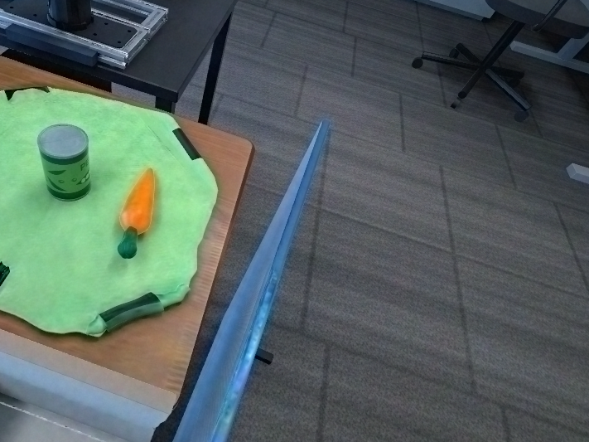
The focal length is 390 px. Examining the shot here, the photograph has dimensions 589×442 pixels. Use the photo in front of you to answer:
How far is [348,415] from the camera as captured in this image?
3.478 feet

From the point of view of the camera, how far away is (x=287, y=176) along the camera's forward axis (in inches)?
60.85

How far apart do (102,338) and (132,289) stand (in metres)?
0.048

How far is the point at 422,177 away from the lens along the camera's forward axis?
5.979 feet

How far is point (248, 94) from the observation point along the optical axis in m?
1.801

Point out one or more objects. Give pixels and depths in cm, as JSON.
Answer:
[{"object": "green can", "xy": [62, 167], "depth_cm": 31.1}, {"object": "carrot", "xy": [132, 210], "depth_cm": 33.3}]

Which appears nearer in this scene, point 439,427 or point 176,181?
point 176,181

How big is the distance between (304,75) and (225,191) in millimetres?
1780

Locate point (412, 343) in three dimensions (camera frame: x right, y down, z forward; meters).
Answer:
(0.321, 0.359, 1.272)

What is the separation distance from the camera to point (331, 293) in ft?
4.199

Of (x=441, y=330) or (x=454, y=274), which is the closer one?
(x=441, y=330)

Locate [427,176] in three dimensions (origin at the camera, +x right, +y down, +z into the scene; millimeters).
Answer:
(522, -189, 1837)

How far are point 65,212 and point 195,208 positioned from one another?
0.129m

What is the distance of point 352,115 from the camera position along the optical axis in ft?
6.421

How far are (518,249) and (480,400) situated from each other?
2.266 ft

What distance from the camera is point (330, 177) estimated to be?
1.623 meters

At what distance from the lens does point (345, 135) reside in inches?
72.30

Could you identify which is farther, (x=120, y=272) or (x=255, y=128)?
(x=255, y=128)
